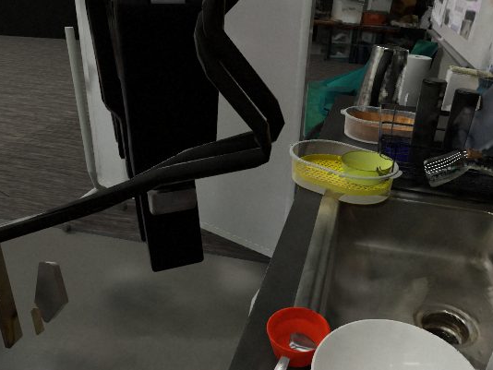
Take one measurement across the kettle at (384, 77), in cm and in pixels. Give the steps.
Physical span ≈ 13.2 cm
Edges: (364, 73), (403, 81)
Apparent span = √((403 - 364)² + (81 - 73)²) = 40 px
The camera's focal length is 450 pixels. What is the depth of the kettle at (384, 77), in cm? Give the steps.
Distance from the camera = focal length · physical span / apparent span = 450 · 13.2 / 40 = 148.5 cm
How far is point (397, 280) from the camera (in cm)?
95.5
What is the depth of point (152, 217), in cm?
17.7
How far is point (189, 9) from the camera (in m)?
0.121
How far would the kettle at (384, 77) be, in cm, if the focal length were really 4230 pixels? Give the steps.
Distance from the camera = focal length · physical span / apparent span = 4230 · 13.2 / 40 = 1395.9 cm
